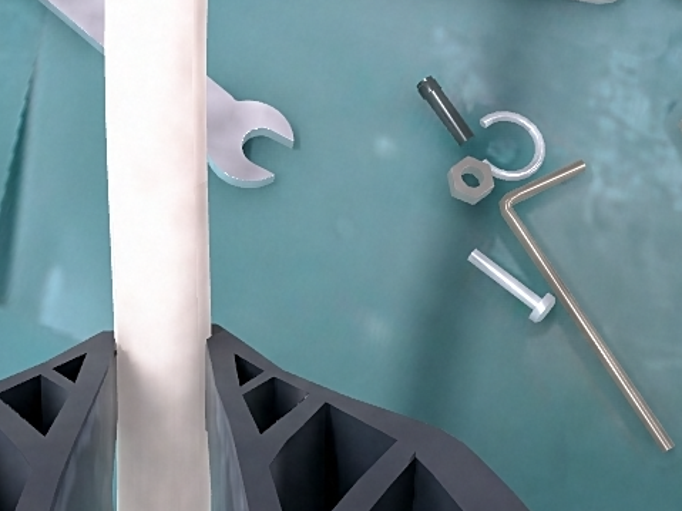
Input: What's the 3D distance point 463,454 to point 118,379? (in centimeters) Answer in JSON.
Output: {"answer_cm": 4.4}
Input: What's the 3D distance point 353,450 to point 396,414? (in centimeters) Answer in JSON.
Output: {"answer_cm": 0.5}
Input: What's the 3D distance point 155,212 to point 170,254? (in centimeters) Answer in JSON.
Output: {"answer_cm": 0.4}
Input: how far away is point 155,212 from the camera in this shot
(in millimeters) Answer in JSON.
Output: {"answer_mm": 106}
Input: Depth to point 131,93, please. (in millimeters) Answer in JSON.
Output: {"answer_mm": 103}
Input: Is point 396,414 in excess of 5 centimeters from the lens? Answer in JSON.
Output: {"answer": true}
